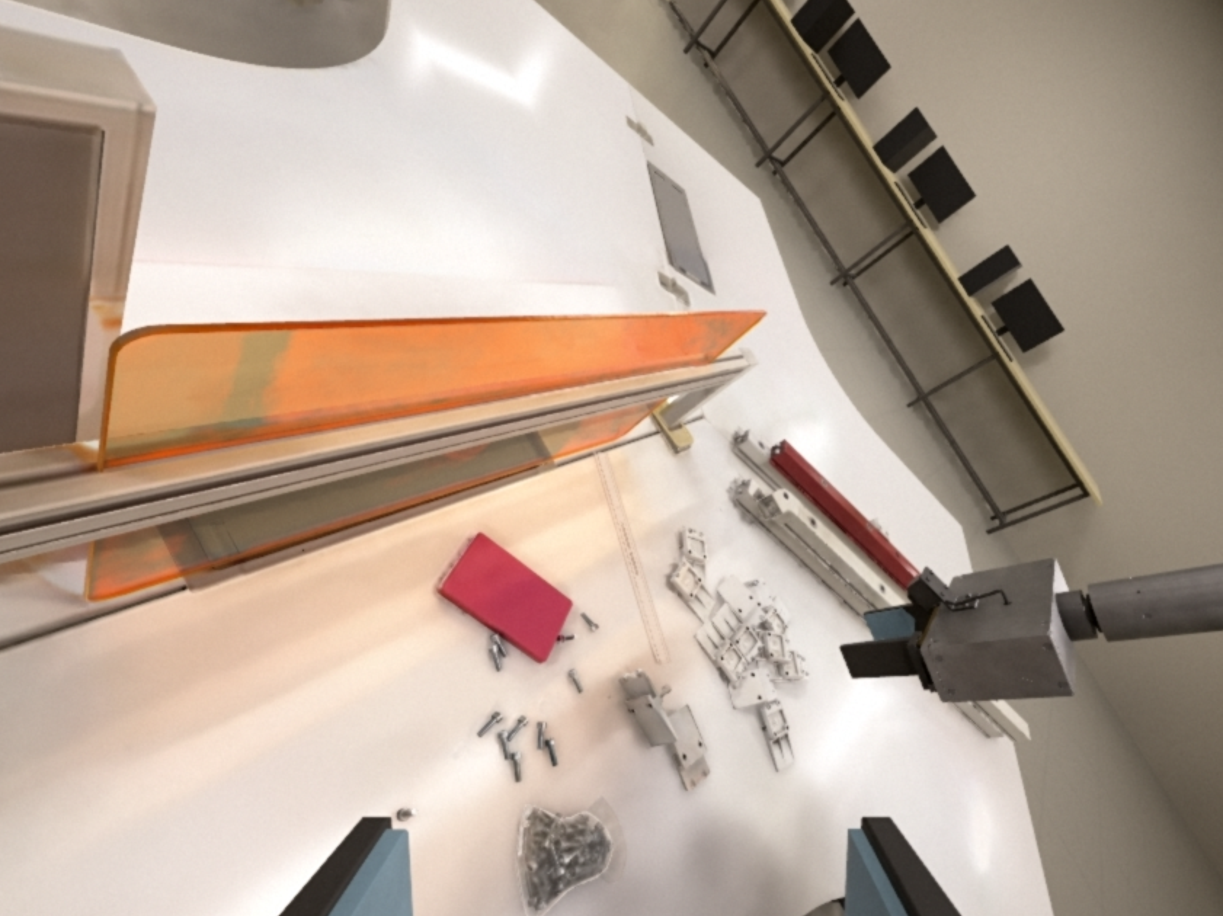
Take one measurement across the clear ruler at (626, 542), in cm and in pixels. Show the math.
True size: about 30.6 cm
Edges: (600, 452), (663, 664)
Apparent size = sqrt((663 - 600)^2 + (664 - 452)^2) = 221 px
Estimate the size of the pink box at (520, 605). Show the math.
True size: about 13.7 cm
Edges: (456, 560), (559, 633)
Apparent size = sqrt((559 - 456)^2 + (633 - 560)^2) = 126 px
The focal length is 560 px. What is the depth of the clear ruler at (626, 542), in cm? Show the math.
Depth = focal length * true size / apparent size = 560 * 30.6 / 221 = 77.5 cm
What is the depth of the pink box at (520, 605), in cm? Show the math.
Depth = focal length * true size / apparent size = 560 * 13.7 / 126 = 60.9 cm
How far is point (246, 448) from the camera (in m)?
0.313
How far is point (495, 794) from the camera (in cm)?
51.0
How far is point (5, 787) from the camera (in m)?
0.329
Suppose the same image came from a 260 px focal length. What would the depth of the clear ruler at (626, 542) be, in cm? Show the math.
Depth = focal length * true size / apparent size = 260 * 30.6 / 221 = 36.0 cm
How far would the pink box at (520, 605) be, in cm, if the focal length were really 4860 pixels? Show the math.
Depth = focal length * true size / apparent size = 4860 * 13.7 / 126 = 528.4 cm
